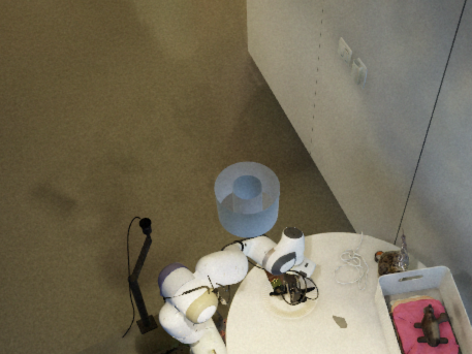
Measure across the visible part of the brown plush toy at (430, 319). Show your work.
True size ≈ 15.8 cm
Opposite edges: (430, 303), (430, 345)
Size in pixels = 345 - 303 = 42 px
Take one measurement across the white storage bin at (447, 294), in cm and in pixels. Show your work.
True size ≈ 31.7 cm
Opposite edges: (384, 334), (465, 310)
Size in pixels = √((465 - 384)² + (334 - 310)²) = 84 px
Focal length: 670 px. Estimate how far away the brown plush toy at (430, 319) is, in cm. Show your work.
Depth = focal length · true size / size in pixels = 670 · 15.8 / 42 = 252.0 cm
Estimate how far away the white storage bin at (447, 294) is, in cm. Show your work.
Depth = focal length · true size / size in pixels = 670 · 31.7 / 84 = 252.8 cm
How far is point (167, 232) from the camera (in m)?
4.090
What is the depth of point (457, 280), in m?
3.111
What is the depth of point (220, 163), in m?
4.415
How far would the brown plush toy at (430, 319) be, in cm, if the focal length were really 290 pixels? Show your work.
Depth = focal length · true size / size in pixels = 290 · 15.8 / 42 = 109.1 cm
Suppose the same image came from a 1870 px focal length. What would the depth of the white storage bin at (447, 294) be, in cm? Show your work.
Depth = focal length · true size / size in pixels = 1870 · 31.7 / 84 = 705.7 cm
